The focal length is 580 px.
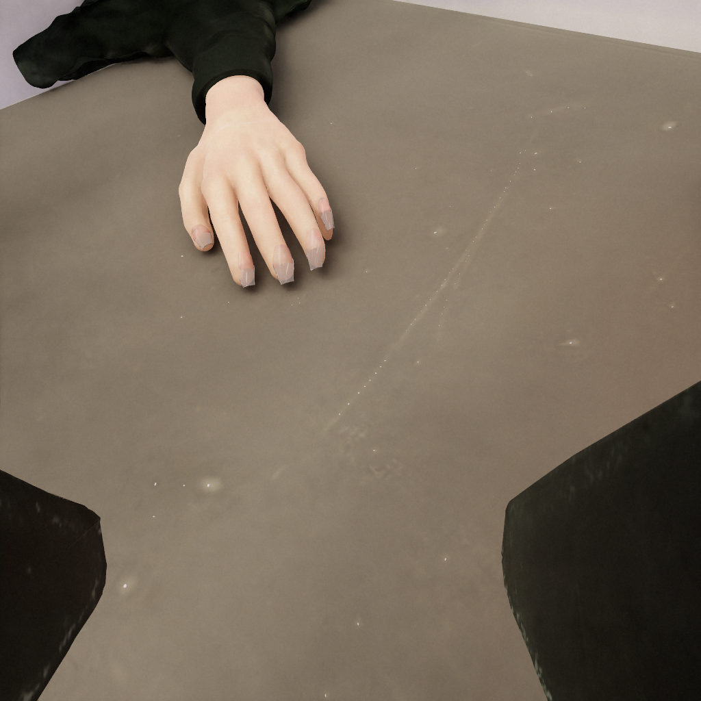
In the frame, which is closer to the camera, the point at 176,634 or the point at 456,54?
the point at 176,634

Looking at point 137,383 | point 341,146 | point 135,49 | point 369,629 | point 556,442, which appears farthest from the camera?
point 135,49

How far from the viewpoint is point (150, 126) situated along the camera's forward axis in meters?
0.528

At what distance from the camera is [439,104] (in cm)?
47.6

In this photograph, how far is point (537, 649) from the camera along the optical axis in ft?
0.236

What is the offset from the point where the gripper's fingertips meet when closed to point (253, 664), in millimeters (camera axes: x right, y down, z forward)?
(-27, 86, 114)

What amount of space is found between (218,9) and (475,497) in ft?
1.893

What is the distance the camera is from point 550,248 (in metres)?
0.329

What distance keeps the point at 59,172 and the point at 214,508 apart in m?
0.378

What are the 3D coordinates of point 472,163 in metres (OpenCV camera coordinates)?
(0.085, -0.130, 0.404)

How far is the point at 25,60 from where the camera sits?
0.611 metres

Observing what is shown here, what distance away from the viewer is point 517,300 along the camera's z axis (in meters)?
0.303

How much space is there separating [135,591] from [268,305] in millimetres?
162

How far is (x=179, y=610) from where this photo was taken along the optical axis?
215mm

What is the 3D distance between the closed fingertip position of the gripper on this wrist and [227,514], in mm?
169

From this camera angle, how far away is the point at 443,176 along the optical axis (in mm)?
398

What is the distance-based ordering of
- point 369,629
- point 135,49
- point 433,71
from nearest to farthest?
point 369,629 < point 433,71 < point 135,49

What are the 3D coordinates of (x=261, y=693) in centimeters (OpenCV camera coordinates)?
(-2.9, 11.3, 19.2)

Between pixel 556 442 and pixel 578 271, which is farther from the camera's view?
pixel 578 271

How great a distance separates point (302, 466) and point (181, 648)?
8.1cm

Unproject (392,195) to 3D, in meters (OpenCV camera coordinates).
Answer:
(0.028, -0.104, 0.391)

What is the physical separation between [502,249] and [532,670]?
22.0 centimetres

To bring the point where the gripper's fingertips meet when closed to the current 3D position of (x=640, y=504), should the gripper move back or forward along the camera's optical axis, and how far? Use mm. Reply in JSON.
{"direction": "back", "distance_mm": 35}

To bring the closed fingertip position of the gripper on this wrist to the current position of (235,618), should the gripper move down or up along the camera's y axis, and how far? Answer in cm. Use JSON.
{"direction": "down", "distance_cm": 7.6}

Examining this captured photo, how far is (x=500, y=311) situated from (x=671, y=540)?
263 mm

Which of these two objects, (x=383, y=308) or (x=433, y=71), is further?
(x=433, y=71)

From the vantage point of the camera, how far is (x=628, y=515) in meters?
0.050
